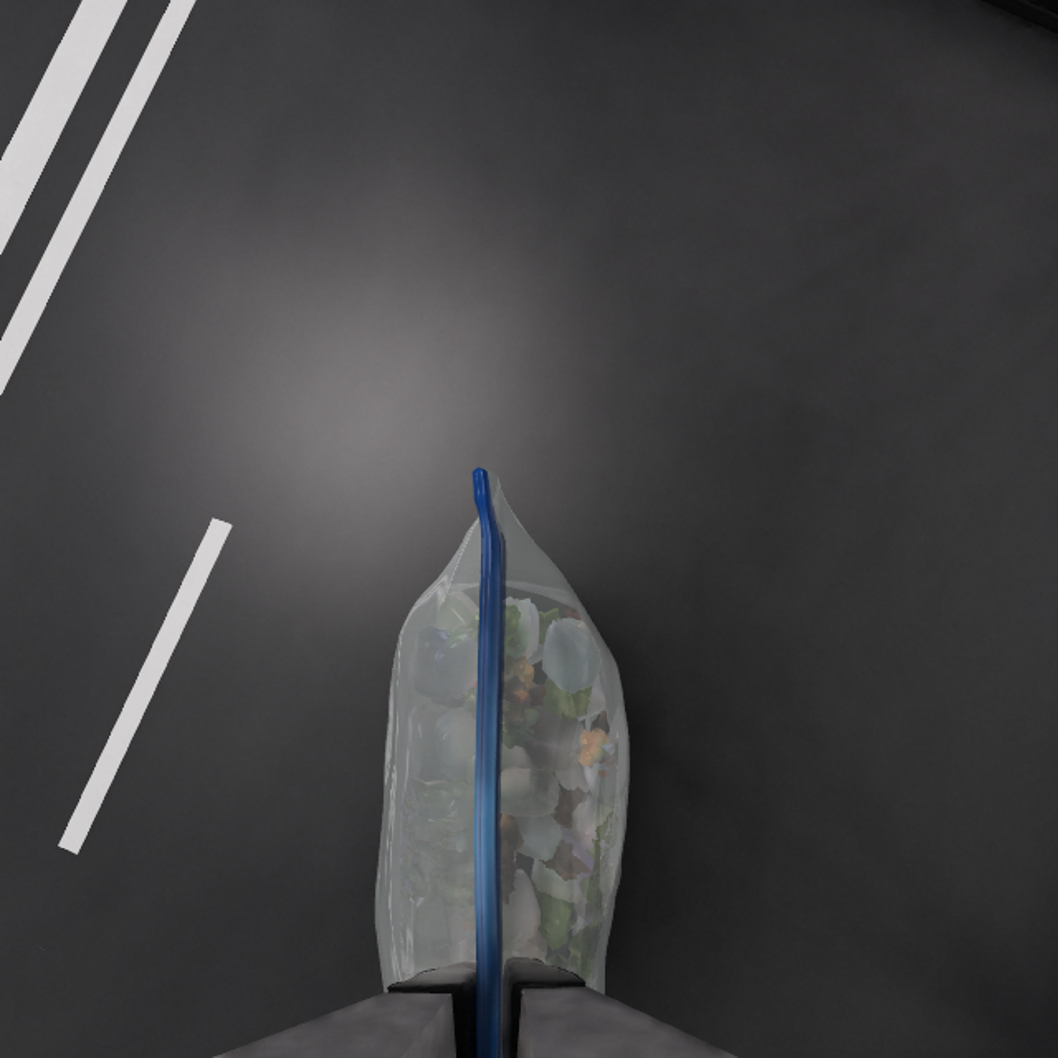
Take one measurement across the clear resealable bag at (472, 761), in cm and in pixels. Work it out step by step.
Actual size ~ 7.6 cm
Opposite edges: (385, 755), (629, 772)
Size in the image = sqrt((629 - 385)**2 + (772 - 755)**2) = 245 px
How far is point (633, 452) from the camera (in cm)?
27.8
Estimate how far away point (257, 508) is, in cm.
27.5
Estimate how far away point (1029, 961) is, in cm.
26.8
